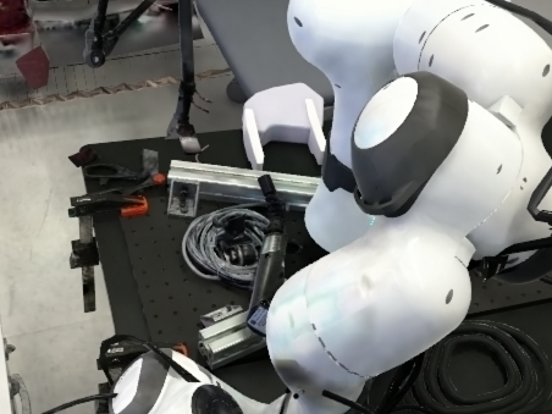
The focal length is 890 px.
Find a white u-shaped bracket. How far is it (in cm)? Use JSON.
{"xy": [281, 122], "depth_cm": 140.6}
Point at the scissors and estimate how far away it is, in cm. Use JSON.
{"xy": [150, 181], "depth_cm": 131.4}
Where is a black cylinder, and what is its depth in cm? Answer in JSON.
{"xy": [266, 269], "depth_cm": 112.7}
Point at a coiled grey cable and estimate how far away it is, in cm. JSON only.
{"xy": [233, 272], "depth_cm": 118.5}
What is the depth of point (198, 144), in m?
1.39
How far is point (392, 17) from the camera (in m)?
0.94
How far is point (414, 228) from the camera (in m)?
0.69
